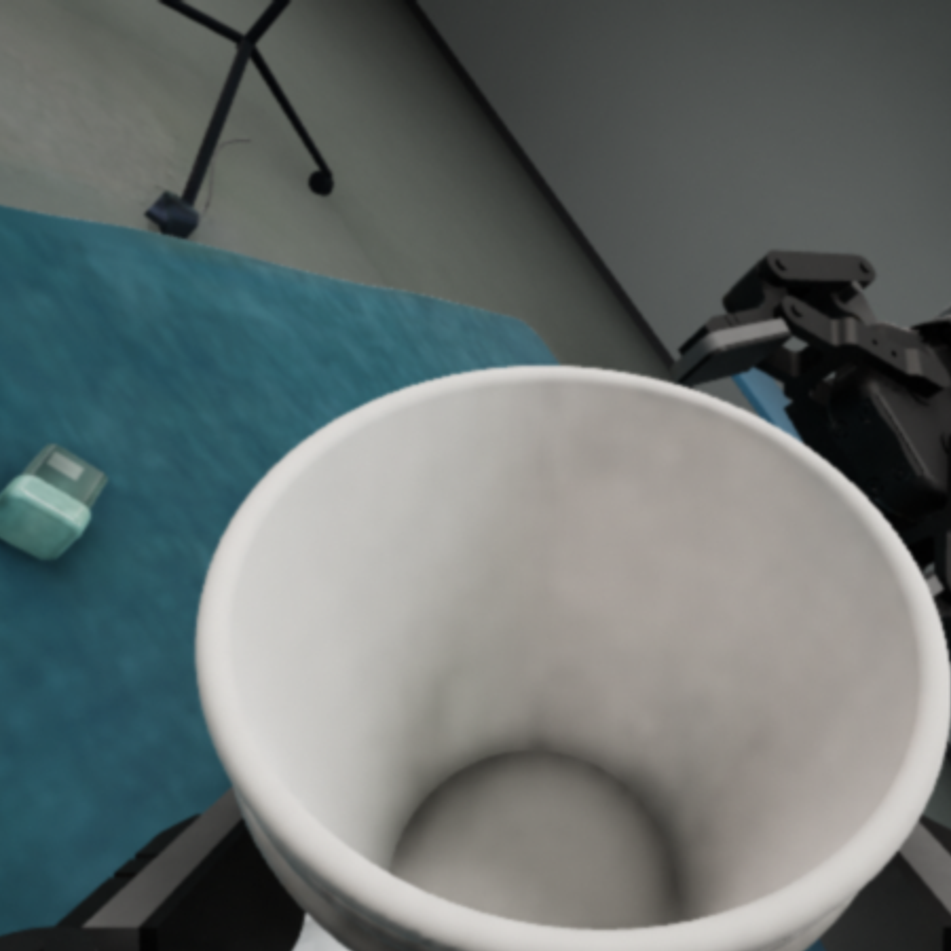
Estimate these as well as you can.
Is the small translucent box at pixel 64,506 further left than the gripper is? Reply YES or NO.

YES.

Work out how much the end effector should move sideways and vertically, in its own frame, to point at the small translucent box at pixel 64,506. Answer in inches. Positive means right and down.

-6.6, -1.4

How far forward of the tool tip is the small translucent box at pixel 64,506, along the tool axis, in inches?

6.4

